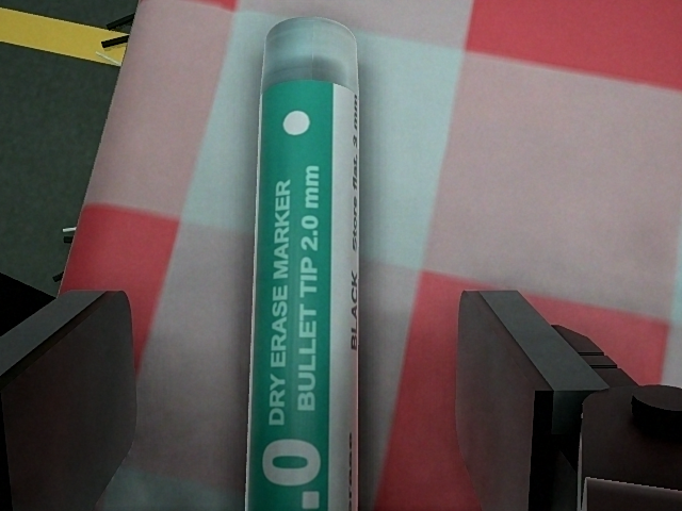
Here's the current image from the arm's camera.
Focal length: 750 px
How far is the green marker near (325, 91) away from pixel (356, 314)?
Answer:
It's about 0.035 meters.
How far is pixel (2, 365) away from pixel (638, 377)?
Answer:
It's about 0.095 meters.
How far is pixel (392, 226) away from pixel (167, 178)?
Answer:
It's about 0.039 meters.
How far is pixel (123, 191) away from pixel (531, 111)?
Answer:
It's about 0.072 meters.
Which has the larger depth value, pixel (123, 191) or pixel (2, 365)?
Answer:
pixel (123, 191)
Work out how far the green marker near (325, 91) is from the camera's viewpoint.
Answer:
That's 0.117 meters.
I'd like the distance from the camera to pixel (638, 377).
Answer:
Its depth is about 0.121 meters.
